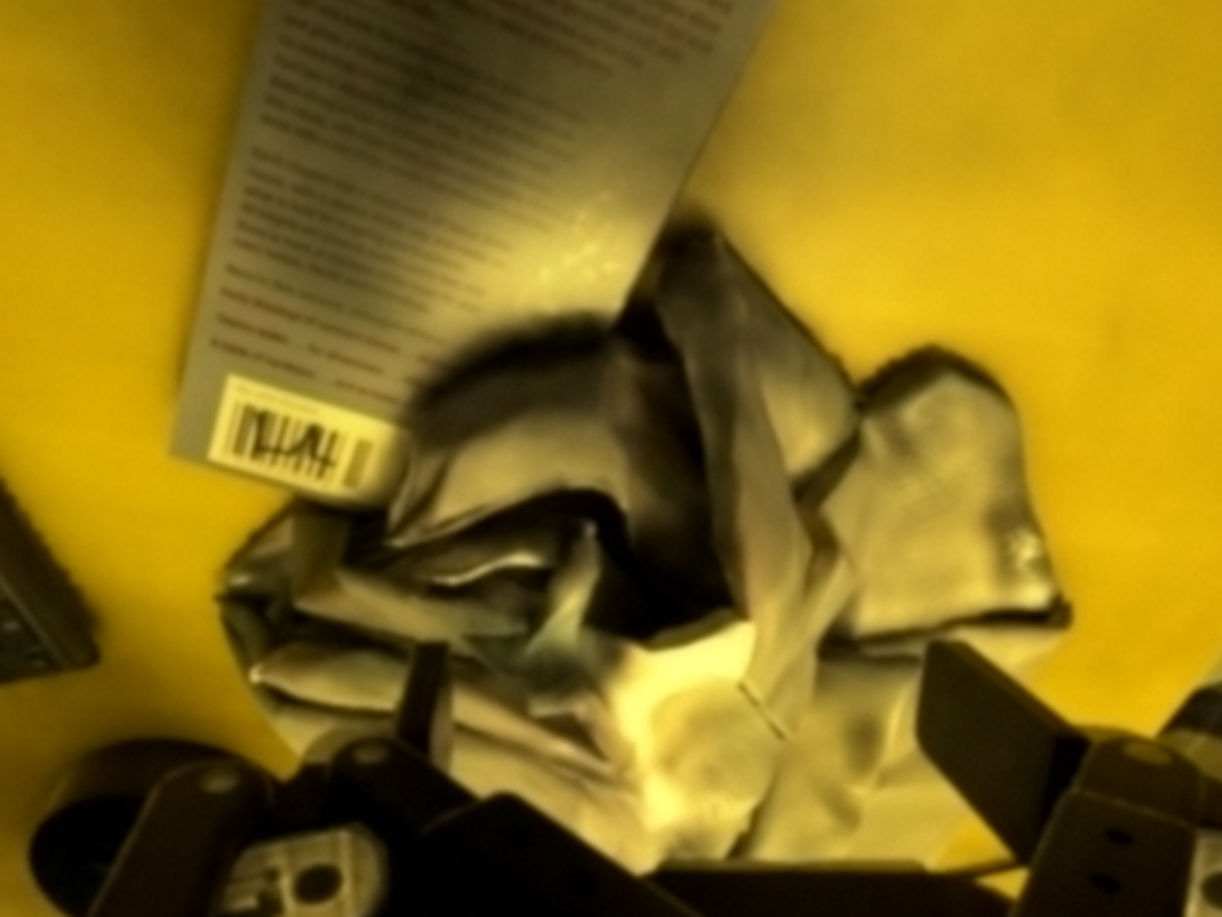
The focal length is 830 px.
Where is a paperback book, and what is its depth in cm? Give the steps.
Location: (467, 144)
Opposite edges: (233, 139), (658, 236)
Span in the image = √((658 − 233)² + (236 − 139)²) = 436 px
Real span ≈ 10.7 cm
Distance = focal length × real span ÷ span in the image = 830 × 10.7 ÷ 436 = 20.4 cm
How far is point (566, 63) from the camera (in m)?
0.191
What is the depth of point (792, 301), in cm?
25.0
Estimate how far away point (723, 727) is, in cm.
20.5
